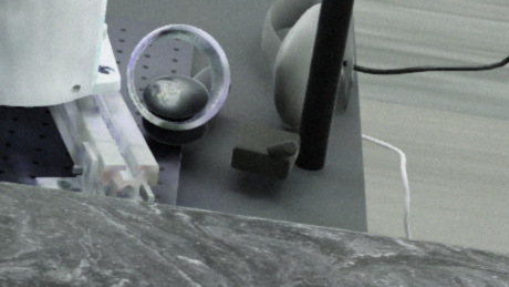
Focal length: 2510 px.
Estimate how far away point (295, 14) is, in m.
2.408
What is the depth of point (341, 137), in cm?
221.3
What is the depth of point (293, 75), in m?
2.133
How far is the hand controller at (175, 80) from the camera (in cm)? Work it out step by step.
Physical size ~ 9.5 cm
Endpoints: (145, 130), (205, 32)
Size in the image = sqrt((205 - 145)**2 + (130 - 32)**2) = 115 px
Distance from the camera = focal length * physical size / size in the image = 2510 * 9.5 / 115 = 207.3 cm
